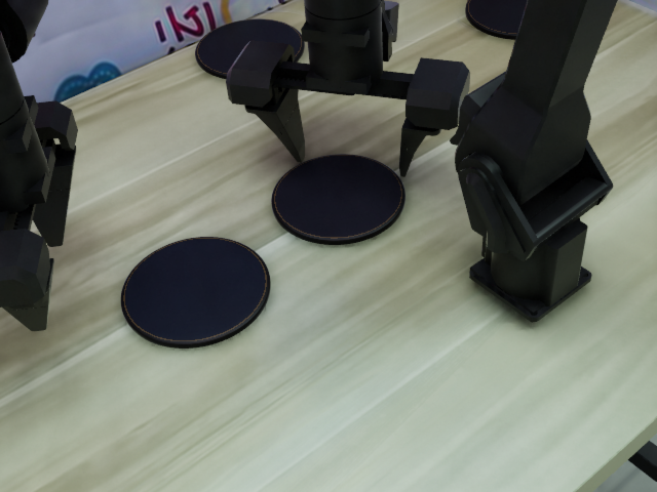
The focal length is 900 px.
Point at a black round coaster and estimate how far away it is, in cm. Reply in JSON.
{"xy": [172, 295], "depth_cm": 67.1}
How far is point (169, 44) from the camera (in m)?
0.94
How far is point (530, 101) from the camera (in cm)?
54.2
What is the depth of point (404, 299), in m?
0.66
